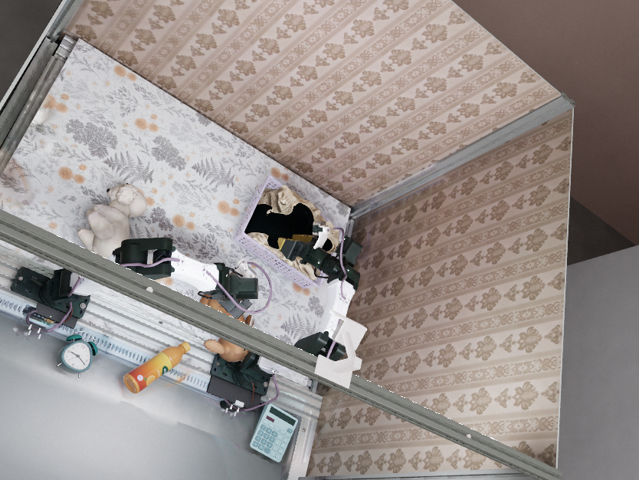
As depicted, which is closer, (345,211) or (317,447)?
(317,447)

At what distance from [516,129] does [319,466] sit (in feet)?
3.915

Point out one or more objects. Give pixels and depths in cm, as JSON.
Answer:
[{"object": "orange juice bottle", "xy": [167, 360], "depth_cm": 198.6}, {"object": "purple plastic laundry basket", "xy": [238, 233], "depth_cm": 227.3}, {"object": "white plush toy", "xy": [106, 225], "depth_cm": 191.8}, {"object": "light blue calculator", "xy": [276, 434], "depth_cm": 217.3}, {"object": "teal alarm clock", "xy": [79, 363], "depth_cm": 185.9}]

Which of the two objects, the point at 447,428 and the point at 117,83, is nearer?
the point at 447,428

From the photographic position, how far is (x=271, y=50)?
205.7 cm

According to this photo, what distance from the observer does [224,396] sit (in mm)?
2120

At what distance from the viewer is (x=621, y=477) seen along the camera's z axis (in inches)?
86.02

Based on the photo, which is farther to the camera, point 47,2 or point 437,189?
point 47,2

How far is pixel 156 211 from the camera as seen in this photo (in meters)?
2.162

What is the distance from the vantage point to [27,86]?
2082 mm

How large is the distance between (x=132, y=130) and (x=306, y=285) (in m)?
0.753

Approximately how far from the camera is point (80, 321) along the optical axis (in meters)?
1.937

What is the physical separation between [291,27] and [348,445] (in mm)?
1230

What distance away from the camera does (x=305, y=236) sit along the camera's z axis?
212.1cm

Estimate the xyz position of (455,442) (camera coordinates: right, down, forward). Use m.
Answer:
(0.263, 0.390, 1.365)

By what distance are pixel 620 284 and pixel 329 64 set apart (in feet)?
4.356

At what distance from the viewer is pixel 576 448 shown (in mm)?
2359

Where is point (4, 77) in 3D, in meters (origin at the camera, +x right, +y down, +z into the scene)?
(-1.241, -0.643, 2.787)
